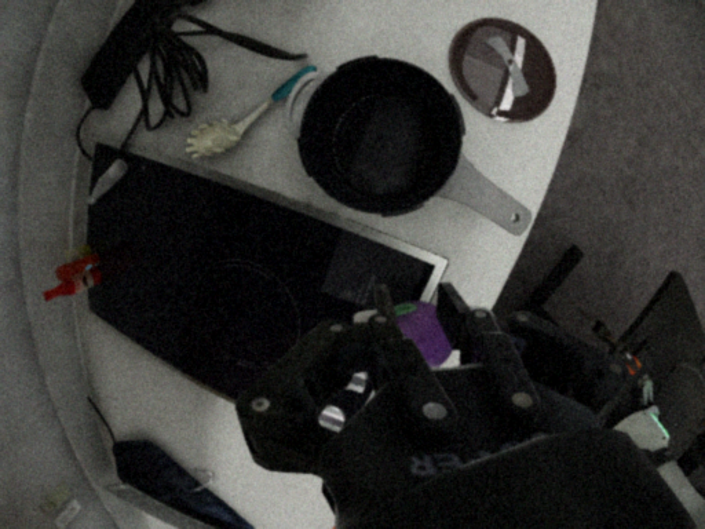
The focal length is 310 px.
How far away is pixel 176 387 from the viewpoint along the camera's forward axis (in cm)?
41.2

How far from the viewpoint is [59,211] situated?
331mm

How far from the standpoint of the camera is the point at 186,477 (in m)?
0.474

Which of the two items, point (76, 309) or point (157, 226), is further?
point (76, 309)

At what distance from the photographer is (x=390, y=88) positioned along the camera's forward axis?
25.0 centimetres

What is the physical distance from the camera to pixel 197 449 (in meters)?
0.458

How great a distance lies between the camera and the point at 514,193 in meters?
0.269

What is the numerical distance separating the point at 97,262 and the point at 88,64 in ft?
0.981

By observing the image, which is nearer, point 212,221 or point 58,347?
point 212,221

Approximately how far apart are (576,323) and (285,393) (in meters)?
1.523

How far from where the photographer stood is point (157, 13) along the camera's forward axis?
0.232 m

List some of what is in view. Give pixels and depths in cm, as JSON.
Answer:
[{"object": "red toy", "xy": [77, 266], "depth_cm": 31.9}, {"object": "pot lid", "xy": [507, 77], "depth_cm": 22.9}]

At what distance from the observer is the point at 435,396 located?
0.249 feet

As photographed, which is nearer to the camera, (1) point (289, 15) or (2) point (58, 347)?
(1) point (289, 15)

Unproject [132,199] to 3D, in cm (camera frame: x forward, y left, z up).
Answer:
(32.5, 28.1, 8.4)

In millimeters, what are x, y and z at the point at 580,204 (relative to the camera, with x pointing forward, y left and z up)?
(1026, -933, 245)

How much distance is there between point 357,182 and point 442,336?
0.161 m

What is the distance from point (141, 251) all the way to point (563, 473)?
442 mm
